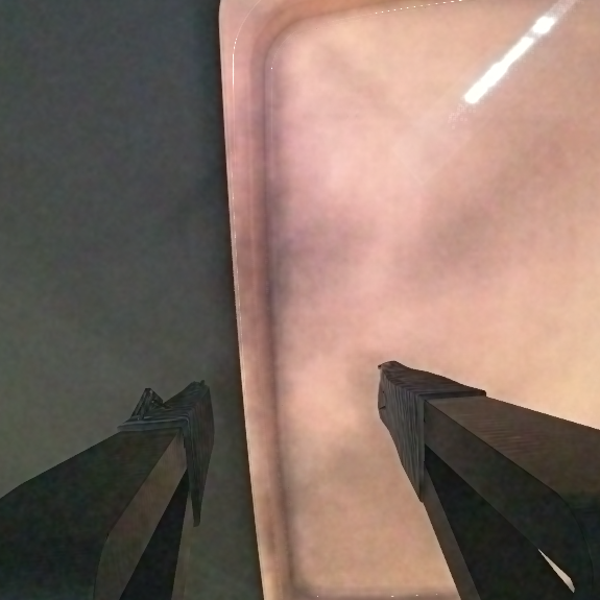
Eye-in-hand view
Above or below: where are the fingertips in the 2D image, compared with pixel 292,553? above
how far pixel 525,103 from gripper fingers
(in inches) 3.3 in
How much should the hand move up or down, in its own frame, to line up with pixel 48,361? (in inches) 0.4 in down
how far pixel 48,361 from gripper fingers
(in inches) 2.8 in
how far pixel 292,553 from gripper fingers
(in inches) 3.4 in
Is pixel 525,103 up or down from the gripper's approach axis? up
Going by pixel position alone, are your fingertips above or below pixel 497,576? above
